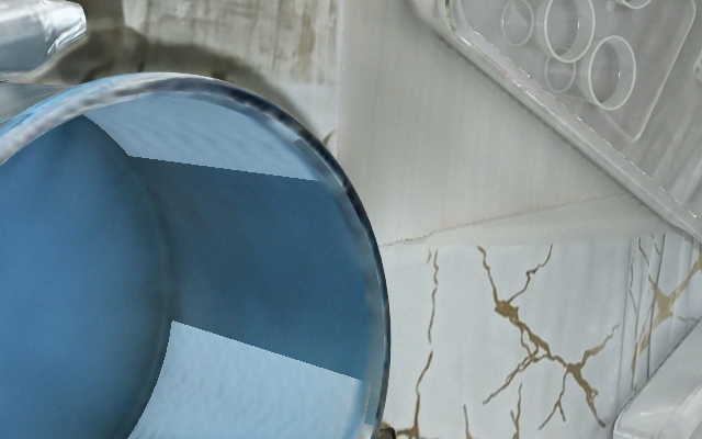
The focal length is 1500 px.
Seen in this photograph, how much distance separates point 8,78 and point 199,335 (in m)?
0.172

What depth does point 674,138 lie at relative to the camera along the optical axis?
3.539 ft

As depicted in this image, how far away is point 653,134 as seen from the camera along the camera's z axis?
106.2 cm

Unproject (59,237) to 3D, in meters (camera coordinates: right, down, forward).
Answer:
(-0.144, 0.009, 0.746)

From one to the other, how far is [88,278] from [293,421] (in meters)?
0.133

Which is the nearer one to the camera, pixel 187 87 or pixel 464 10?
pixel 187 87

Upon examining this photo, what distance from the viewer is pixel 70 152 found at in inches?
29.31

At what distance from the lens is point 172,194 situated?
760 mm

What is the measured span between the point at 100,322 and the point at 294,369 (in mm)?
113

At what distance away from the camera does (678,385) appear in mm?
1065

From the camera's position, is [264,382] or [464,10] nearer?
[264,382]

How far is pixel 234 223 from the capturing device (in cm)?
73.3

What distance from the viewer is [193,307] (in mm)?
779

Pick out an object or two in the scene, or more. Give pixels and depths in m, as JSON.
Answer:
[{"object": "clear cup", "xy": [608, 77], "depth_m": 0.979}]

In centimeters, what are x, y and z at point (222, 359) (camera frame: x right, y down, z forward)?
(-6.5, 7.1, 76.0)

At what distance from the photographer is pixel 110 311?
77.2 cm

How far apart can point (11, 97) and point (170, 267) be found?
19.2cm
